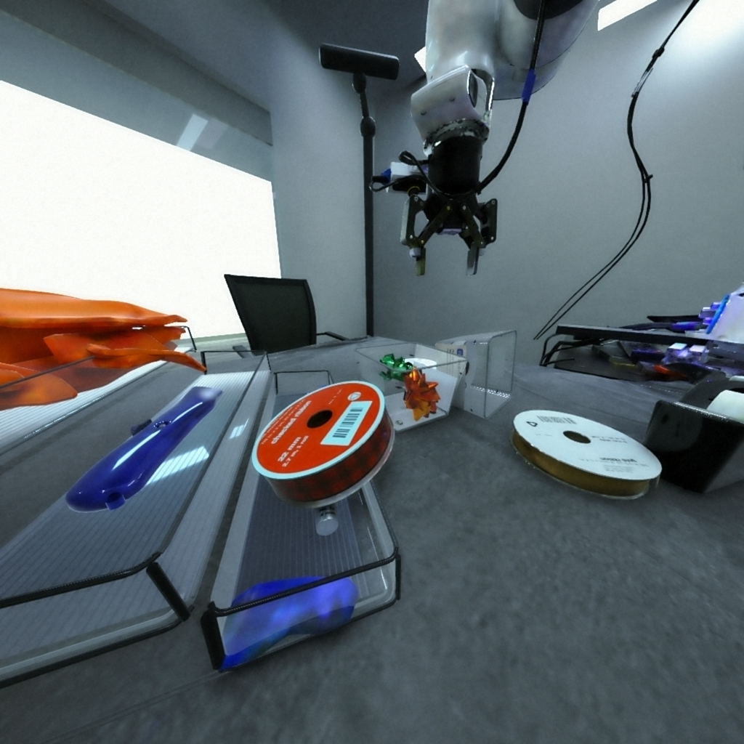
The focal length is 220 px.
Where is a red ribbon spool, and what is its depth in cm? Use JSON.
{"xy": [333, 426], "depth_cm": 14.8}
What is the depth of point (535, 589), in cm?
11.5
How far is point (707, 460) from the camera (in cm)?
16.2
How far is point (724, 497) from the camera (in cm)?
17.2
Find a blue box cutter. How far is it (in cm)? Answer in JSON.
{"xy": [153, 447], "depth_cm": 12.7}
